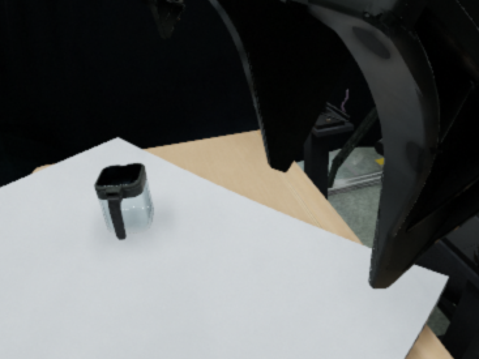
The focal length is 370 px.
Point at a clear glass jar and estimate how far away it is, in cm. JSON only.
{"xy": [129, 206], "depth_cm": 53.4}
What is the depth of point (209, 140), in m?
0.92
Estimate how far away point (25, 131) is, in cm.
172.4
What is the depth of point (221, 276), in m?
0.46
